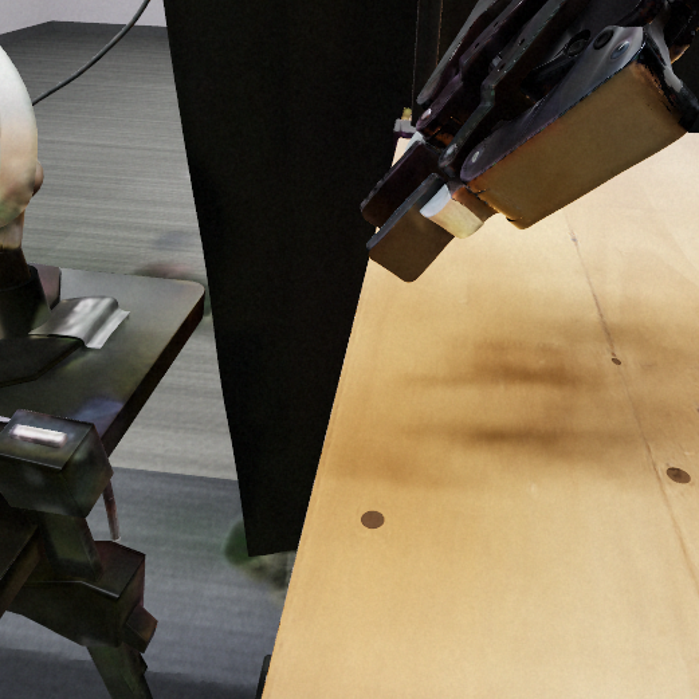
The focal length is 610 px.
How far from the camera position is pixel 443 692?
185 millimetres

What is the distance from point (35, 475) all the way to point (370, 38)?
617 mm

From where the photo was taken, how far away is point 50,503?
0.237 m

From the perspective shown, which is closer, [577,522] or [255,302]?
[577,522]

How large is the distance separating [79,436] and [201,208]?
0.592 m

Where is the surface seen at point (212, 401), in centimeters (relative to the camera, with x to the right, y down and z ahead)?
(-35.0, 13.3, 157.8)

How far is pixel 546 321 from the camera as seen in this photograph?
13.59 inches

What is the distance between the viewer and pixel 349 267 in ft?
2.797

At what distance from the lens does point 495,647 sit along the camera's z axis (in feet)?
0.642

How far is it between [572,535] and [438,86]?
0.181m

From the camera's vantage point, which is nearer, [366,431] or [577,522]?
[577,522]

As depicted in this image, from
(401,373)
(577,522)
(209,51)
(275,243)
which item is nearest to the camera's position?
(577,522)

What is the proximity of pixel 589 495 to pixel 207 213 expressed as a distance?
65.1 cm

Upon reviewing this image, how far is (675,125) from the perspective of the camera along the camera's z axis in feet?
0.478

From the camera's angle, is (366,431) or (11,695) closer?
(366,431)

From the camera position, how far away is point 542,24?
6.80 inches

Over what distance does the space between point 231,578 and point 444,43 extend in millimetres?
987

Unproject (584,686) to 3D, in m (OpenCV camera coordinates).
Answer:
(0.072, 0.102, 0.186)

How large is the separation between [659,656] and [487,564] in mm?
59

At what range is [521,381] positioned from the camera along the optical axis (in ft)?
0.990

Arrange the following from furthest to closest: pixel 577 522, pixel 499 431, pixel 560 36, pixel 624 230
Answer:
pixel 624 230
pixel 499 431
pixel 577 522
pixel 560 36

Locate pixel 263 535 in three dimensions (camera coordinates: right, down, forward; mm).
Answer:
(-162, 354, 1177)

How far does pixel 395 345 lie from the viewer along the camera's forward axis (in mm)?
326
